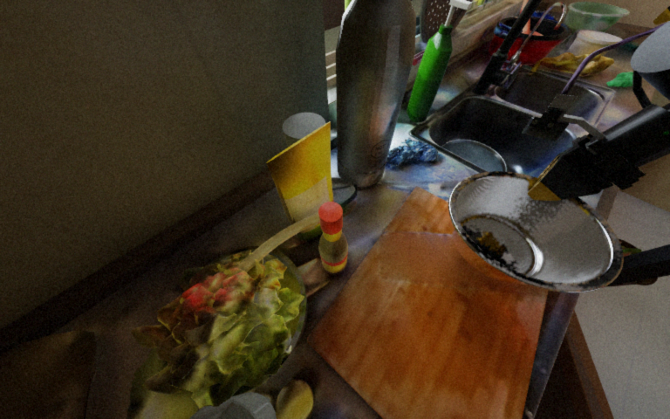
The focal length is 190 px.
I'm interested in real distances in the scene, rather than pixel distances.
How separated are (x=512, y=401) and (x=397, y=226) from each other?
0.288 meters

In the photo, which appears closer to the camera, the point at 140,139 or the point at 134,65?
the point at 134,65

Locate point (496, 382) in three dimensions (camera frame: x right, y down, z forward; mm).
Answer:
(227, 243, 272)

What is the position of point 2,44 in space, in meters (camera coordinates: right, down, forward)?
(-0.312, -0.154, 0.182)

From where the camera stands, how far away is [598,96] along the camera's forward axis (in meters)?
0.694

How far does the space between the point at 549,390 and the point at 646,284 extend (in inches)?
41.99

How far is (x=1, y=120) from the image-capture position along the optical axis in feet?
0.671

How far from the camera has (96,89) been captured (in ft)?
0.770

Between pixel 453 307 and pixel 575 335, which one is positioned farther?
pixel 575 335

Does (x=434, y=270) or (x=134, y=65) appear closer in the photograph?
(x=134, y=65)

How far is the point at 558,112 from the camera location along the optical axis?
0.262 meters

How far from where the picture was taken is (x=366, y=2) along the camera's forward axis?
0.238 metres

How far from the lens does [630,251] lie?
3.007 ft

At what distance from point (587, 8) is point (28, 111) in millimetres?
2045

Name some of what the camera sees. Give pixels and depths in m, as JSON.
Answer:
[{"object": "red container", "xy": [534, 50], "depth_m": 0.758}, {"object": "metallic flask", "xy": [366, 58], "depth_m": 0.264}, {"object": "black faucet", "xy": [483, 83], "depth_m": 0.684}, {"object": "yellow white container", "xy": [303, 164], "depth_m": 0.260}, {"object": "silver metal bowl", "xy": [561, 246], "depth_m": 0.295}, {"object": "salad container", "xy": [242, 290], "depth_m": 0.246}]

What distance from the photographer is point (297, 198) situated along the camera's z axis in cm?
29.8

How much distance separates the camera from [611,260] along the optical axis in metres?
0.232

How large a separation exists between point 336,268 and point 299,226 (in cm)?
9.8
